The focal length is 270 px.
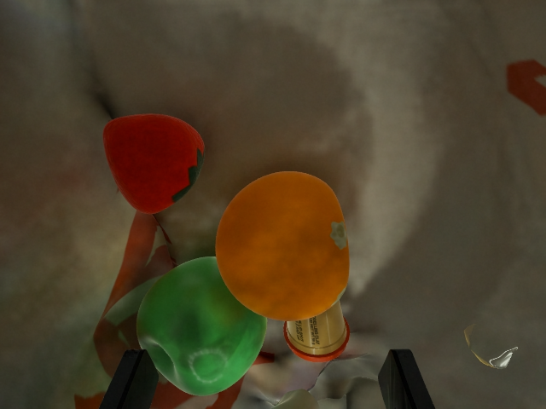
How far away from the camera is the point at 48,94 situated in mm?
109

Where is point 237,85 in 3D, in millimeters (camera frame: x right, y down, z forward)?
(-18, -59, 133)

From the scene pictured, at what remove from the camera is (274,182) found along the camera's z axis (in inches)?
4.84

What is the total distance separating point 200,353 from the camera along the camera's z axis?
5.47 inches

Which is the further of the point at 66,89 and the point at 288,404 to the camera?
the point at 288,404

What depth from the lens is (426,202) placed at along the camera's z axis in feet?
0.545

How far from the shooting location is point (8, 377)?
100 mm

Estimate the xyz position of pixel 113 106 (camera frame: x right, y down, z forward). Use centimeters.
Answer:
(-8.3, -5.2, 14.0)

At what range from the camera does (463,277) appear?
19.4 cm

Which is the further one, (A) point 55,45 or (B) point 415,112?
(B) point 415,112

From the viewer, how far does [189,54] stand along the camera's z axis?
0.126 meters

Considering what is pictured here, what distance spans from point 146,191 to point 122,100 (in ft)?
0.206

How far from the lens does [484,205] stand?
0.161m

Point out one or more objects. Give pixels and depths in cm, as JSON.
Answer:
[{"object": "toy strawberry", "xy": [147, 156], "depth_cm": 10.2}, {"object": "orange", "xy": [273, 250], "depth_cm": 10.7}]

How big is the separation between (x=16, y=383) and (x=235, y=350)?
90mm

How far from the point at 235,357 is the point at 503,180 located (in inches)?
6.96

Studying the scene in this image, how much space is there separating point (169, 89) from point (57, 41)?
0.150 ft

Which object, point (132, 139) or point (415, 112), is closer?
point (132, 139)
